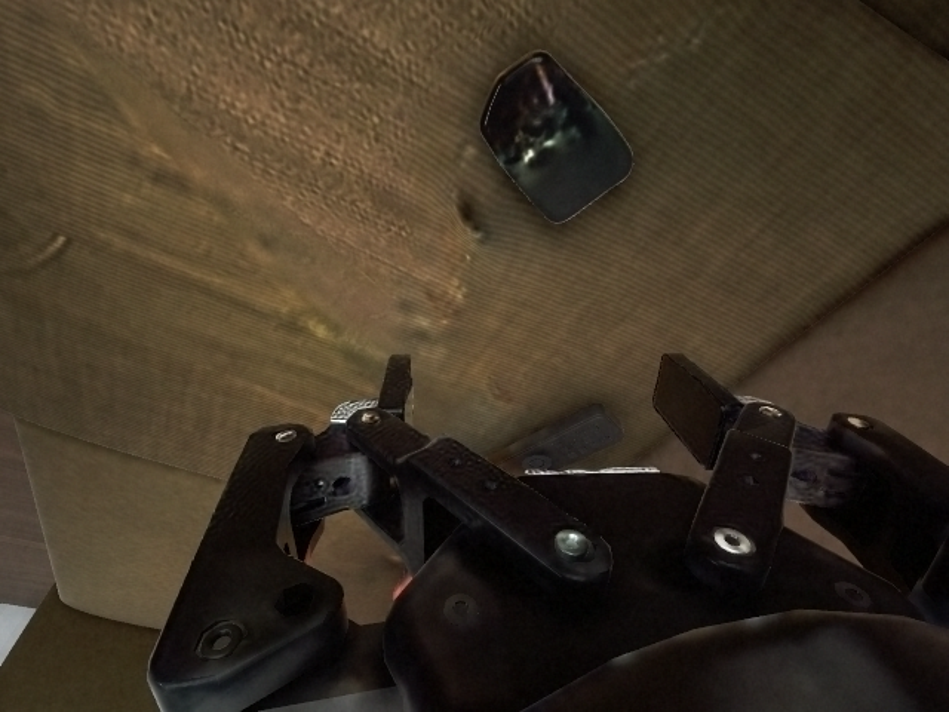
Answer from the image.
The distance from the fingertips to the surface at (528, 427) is 23.7 centimetres.
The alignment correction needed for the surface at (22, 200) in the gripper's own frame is 26.0 centimetres left and 4.4 centimetres up.
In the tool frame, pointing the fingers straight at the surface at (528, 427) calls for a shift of 3.9 centimetres right and 15.0 centimetres down.
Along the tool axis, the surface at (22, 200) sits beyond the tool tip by 13.4 centimetres.
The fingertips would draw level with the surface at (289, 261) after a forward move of 13.4 centimetres.
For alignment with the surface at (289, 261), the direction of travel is left.
